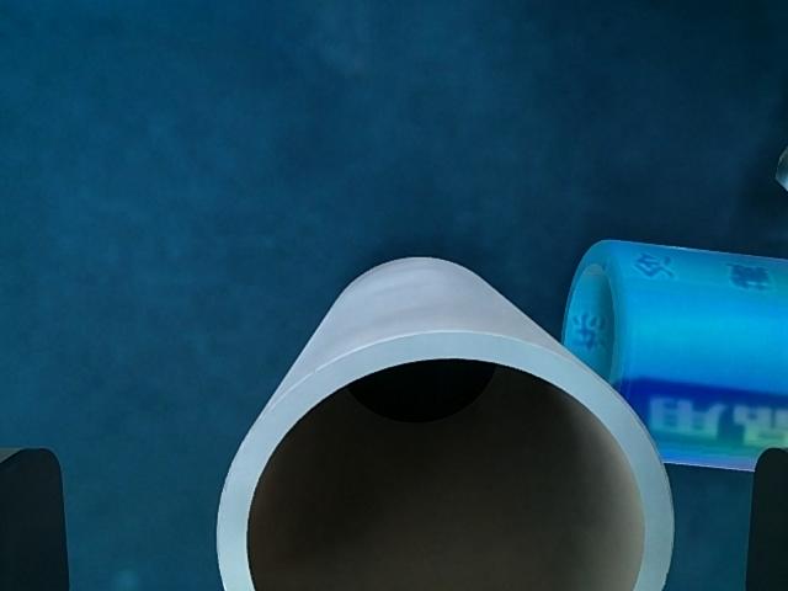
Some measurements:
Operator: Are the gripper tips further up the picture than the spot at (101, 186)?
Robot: No.
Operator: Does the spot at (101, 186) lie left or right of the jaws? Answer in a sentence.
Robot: Relative to the gripper, the spot at (101, 186) is on the left.
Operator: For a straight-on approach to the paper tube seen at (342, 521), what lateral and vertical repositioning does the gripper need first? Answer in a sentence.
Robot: Depth aside, aligning with the paper tube seen at (342, 521) needs a move of 10 mm to the left and 14 mm down.
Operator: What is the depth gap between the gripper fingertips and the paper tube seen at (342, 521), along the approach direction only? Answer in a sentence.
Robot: In the pointing direction, the distance still to close between the jaws and the paper tube seen at (342, 521) is 27 mm.
